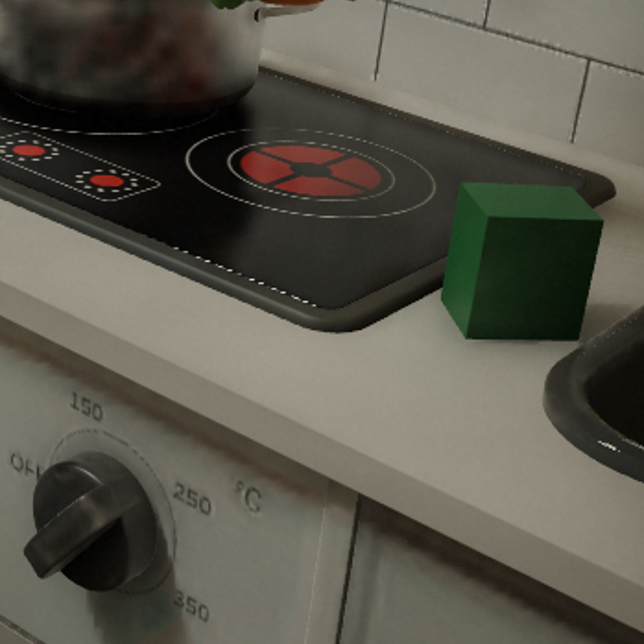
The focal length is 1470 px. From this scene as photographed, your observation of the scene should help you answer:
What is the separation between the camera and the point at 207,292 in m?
0.435

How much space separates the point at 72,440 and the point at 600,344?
158 mm

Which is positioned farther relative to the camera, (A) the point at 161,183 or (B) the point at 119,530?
(A) the point at 161,183

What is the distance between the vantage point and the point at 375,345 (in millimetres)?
417

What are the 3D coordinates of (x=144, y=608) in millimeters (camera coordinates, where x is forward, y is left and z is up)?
(444, 53, -86)

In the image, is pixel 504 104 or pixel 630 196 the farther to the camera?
pixel 504 104

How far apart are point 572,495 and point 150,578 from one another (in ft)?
0.467

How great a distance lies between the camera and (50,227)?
464 millimetres

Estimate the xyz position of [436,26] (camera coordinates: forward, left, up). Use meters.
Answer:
(0.630, -0.049, 0.127)

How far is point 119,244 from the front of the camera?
1.495ft

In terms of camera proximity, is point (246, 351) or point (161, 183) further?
point (161, 183)

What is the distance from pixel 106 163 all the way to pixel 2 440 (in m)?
0.109

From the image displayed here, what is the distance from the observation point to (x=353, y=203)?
0.506 m

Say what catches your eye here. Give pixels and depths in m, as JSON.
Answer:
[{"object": "oven knob", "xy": [89, 512], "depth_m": 0.414}, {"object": "pot", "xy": [63, 34], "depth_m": 0.534}, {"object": "green block", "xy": [519, 248], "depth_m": 0.417}]

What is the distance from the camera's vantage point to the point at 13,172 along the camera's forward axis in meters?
0.494

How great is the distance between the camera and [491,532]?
0.347 m

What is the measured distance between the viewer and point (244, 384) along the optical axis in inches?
15.20

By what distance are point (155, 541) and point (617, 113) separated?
27.7 cm
